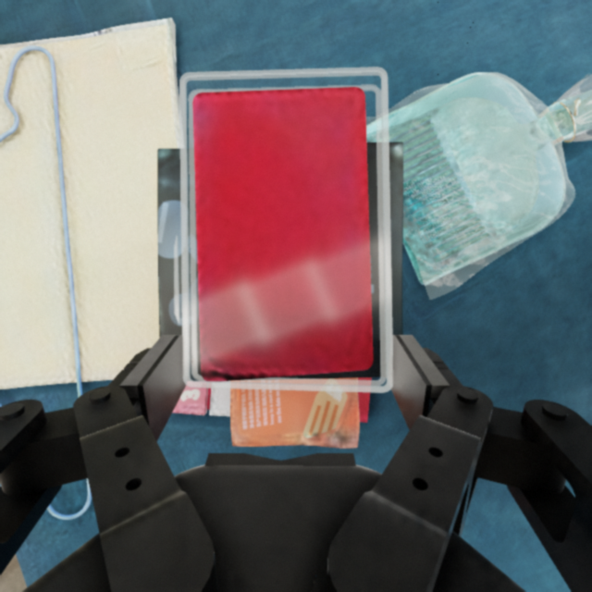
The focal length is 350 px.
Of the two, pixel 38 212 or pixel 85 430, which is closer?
pixel 85 430

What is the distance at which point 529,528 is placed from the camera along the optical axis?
0.294 m

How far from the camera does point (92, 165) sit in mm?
298

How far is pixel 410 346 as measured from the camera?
120 millimetres

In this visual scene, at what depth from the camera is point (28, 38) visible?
311 millimetres

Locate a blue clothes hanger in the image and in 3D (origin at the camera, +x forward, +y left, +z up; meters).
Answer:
(8, 83), at (0.296, 0.246, 0.182)

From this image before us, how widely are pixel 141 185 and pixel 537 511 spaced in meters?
0.317

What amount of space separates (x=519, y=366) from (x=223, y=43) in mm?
387

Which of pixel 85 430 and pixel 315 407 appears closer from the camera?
pixel 85 430

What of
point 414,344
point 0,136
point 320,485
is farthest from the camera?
point 0,136

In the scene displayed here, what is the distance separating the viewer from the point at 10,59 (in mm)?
302

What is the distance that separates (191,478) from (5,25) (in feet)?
1.456

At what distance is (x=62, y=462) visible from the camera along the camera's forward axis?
8.5 cm

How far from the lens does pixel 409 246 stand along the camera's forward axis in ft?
0.986

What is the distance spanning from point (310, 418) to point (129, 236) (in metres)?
0.209

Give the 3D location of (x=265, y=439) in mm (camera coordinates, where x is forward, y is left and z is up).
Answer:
(231, 21, -96)

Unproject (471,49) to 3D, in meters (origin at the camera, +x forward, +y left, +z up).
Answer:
(0.309, -0.157, 0.220)

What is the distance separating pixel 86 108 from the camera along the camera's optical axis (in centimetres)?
30.0
